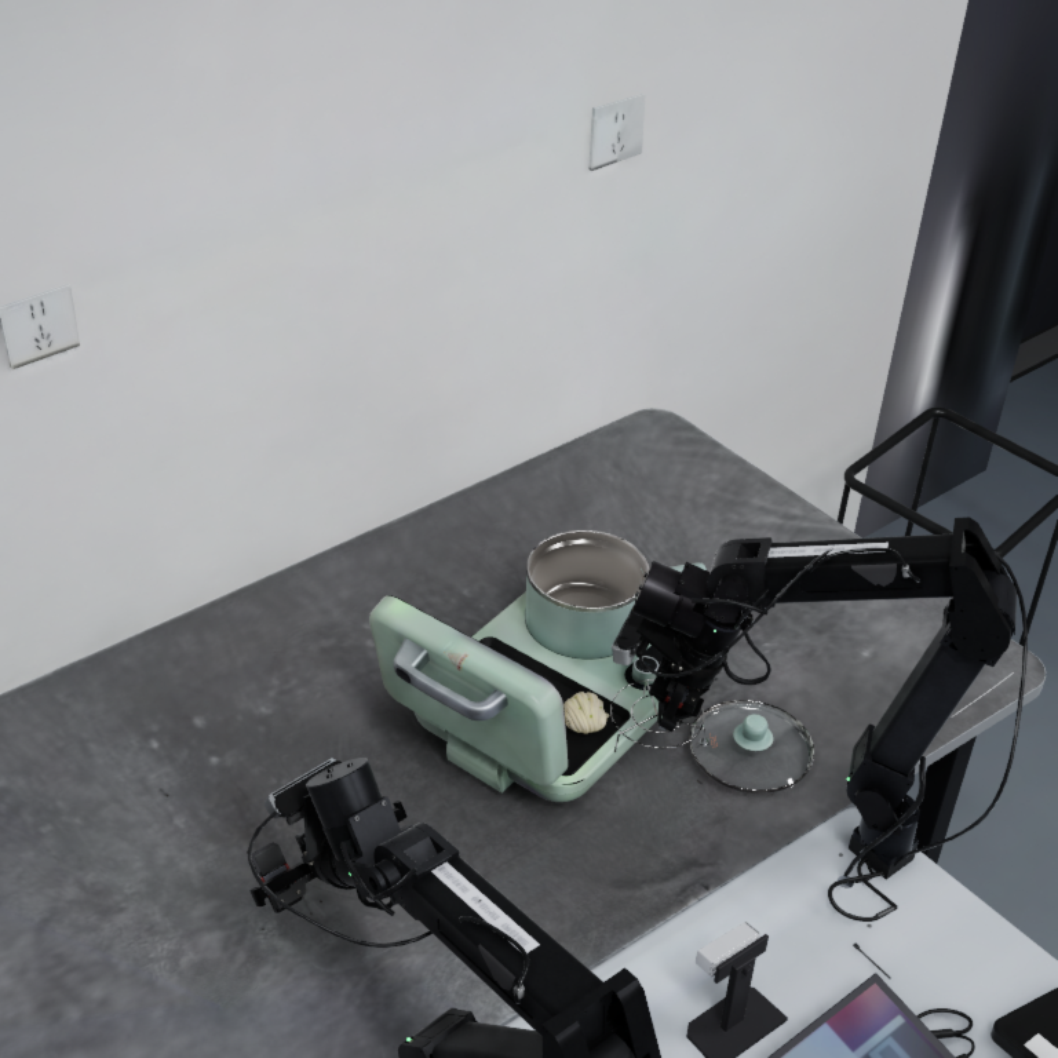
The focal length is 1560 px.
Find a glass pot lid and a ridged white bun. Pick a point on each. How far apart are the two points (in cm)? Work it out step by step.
Glass pot lid: at (733, 736), depth: about 194.3 cm
Ridged white bun: at (587, 711), depth: about 188.6 cm
Difference in the image plane: about 18.7 cm
Depth difference = 194.3 - 188.6 = 5.7 cm
Total distance = sqrt(difference in the image plane^2 + depth difference^2) = sqrt(18.7^2 + 5.7^2) = 19.5 cm
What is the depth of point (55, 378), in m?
1.809
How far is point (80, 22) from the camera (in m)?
1.608
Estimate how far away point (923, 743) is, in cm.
168.0
